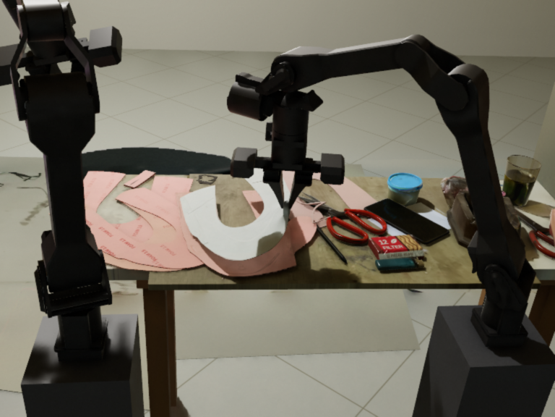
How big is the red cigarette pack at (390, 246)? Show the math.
Real size: about 9.3 cm
Opposite edges: (370, 247), (421, 246)
Size in pixels = sqrt((421 - 370)^2 + (247 - 246)^2) = 51 px
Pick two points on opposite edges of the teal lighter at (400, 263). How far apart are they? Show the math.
Real size: about 8.7 cm
Opposite edges: (375, 265), (423, 262)
Size in pixels = sqrt((423 - 375)^2 + (265 - 262)^2) = 48 px
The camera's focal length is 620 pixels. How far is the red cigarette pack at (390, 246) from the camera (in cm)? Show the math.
Distance = focal length * real size / size in pixels = 620 * 9.3 / 51 = 113.1 cm
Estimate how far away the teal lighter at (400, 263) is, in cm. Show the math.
Distance = focal length * real size / size in pixels = 620 * 8.7 / 48 = 112.4 cm
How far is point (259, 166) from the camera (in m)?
1.04
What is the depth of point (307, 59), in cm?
90.2
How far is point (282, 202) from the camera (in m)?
1.07
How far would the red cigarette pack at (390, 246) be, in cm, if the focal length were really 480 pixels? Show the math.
Distance = focal length * real size / size in pixels = 480 * 9.3 / 51 = 87.5 cm
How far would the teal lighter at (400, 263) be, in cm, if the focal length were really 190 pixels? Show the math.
Distance = focal length * real size / size in pixels = 190 * 8.7 / 48 = 34.4 cm
